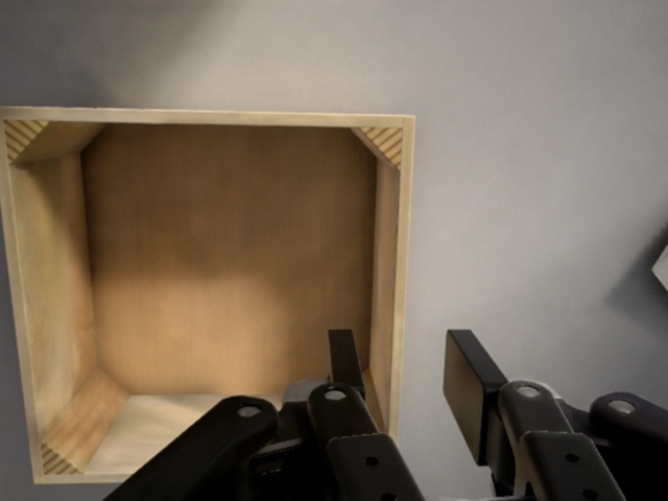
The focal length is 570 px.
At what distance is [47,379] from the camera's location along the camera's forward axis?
205mm

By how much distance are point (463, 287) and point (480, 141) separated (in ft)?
0.216

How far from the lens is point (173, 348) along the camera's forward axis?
0.255m

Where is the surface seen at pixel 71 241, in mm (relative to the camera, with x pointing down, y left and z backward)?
(-3, 104, -225)

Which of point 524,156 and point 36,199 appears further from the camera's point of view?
point 524,156

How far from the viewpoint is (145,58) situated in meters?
0.229

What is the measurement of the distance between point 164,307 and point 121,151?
0.069m

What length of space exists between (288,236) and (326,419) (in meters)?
0.141

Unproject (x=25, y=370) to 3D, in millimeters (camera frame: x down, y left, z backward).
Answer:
(40, 104, -193)

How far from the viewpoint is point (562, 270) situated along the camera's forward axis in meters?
0.260

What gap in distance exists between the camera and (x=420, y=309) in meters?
0.261

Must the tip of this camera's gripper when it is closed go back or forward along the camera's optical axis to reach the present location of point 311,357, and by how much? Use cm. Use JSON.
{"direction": "forward", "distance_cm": 8.9}

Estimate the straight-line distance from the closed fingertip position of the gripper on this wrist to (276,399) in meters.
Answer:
0.105

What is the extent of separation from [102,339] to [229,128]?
0.358 feet

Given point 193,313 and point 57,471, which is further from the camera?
point 193,313

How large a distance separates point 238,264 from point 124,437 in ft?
0.271

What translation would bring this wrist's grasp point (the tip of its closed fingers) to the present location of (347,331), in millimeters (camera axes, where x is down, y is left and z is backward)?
(-11, 15, 7)

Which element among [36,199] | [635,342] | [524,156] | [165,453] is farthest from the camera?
[635,342]

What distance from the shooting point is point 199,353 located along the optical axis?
256 mm

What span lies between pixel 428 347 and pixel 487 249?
53 millimetres

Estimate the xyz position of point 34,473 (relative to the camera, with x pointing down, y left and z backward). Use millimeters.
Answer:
(79, 106, -203)

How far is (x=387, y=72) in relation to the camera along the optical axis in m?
0.235

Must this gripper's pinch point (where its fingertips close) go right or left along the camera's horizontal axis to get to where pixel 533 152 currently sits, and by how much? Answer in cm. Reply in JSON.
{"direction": "right", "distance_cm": 6.8}

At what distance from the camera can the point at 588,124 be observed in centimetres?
24.4

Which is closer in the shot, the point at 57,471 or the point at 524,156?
the point at 57,471

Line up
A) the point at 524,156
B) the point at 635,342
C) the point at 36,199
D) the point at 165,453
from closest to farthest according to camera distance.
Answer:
the point at 165,453
the point at 36,199
the point at 524,156
the point at 635,342

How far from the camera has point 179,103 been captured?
0.234 m
